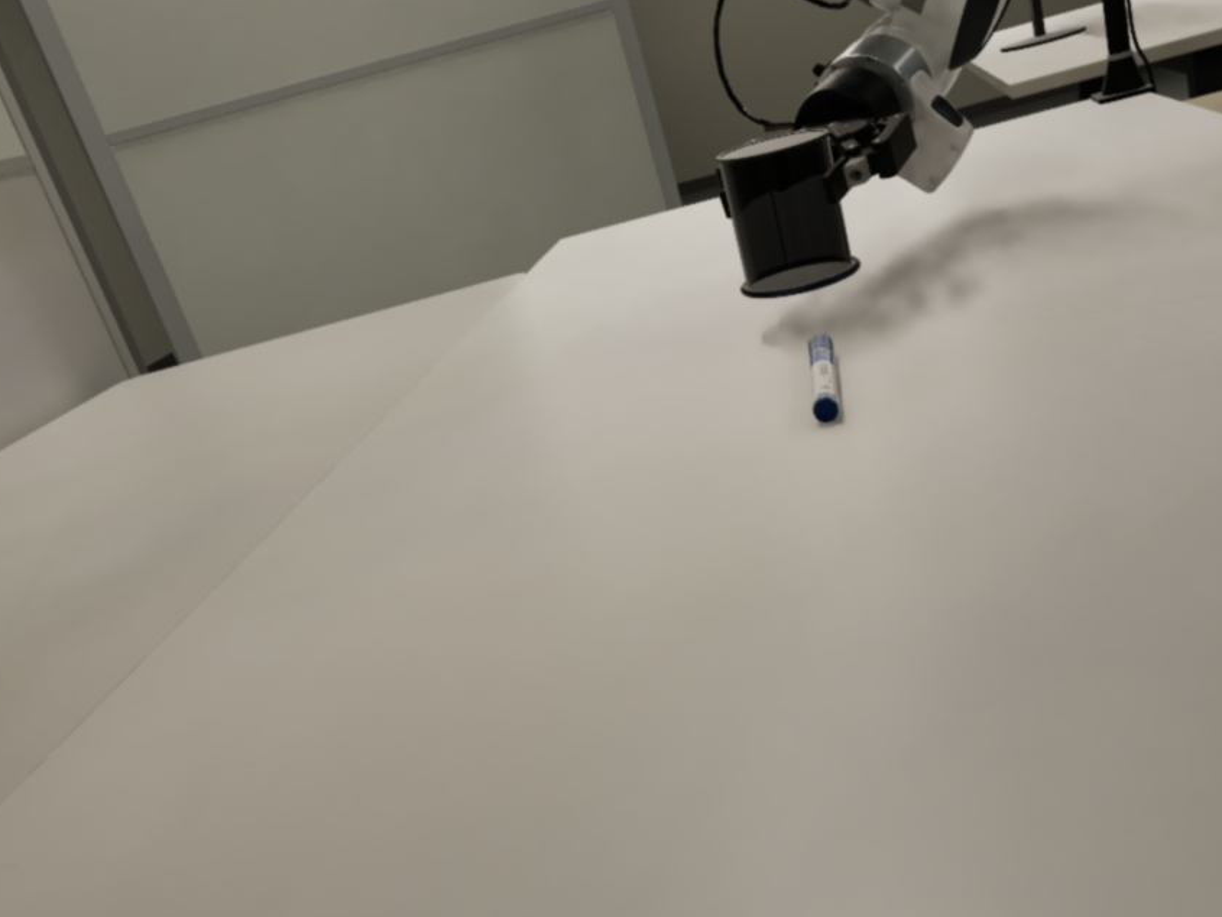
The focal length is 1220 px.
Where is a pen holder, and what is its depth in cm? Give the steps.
Pixel: (775, 217)
Endpoints: (768, 138), (804, 292)
Size in pixels = sqrt((804 - 768)**2 + (292 - 138)**2) = 158 px
True size ~ 11.8 cm
Distance = focal length * true size / size in pixels = 1220 * 11.8 / 158 = 91.1 cm
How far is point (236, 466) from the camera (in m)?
1.005
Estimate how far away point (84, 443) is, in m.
1.302
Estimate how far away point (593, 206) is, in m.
2.220
